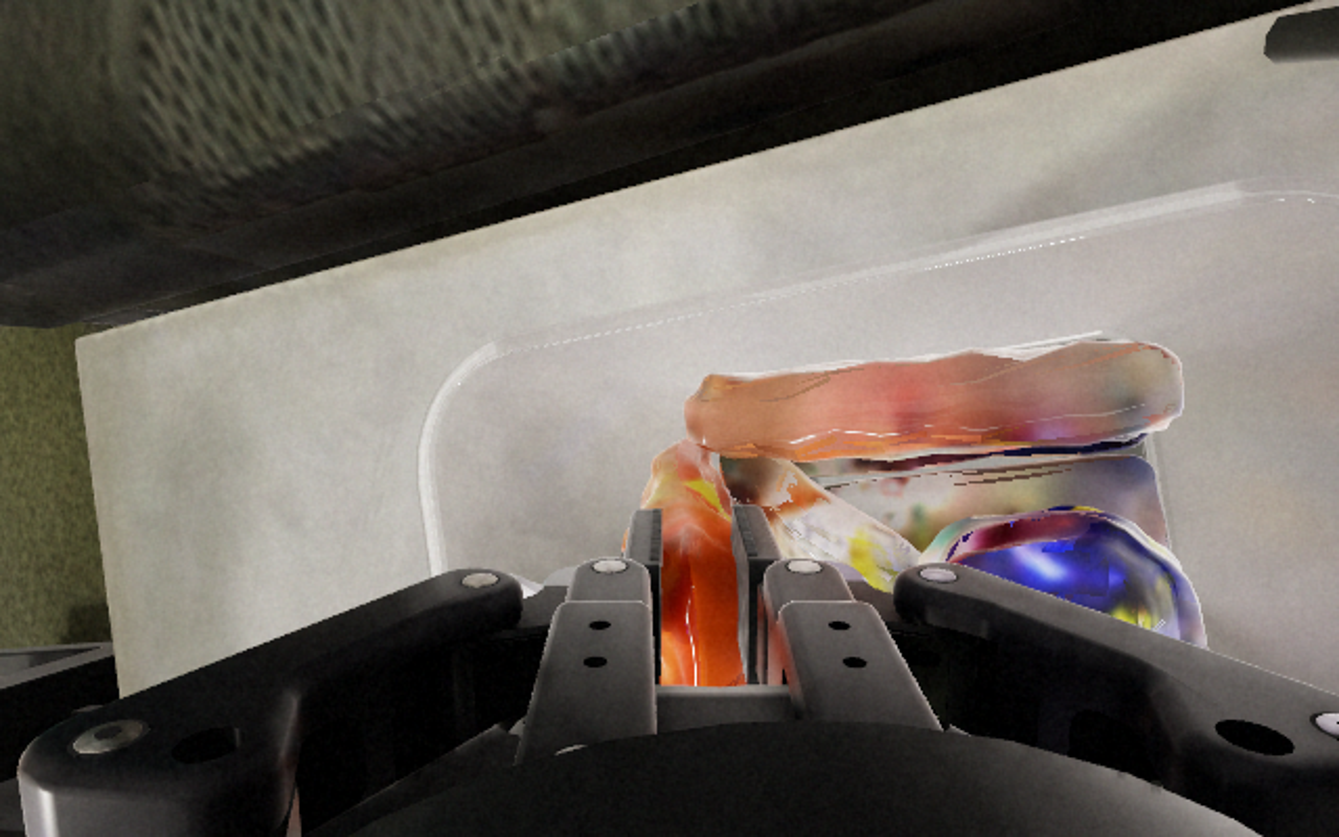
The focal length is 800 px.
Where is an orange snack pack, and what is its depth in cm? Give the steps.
Location: (802, 406)
Opposite edges: (684, 422), (1183, 385)
Size in pixels = sqrt((1183 - 684)^2 + (422 - 385)^2) = 500 px
True size ≈ 11.3 cm
Distance from the camera = focal length * true size / size in pixels = 800 * 11.3 / 500 = 18.1 cm
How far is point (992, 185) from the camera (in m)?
0.254
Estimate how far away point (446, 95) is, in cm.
38.8
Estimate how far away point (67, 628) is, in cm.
108.1
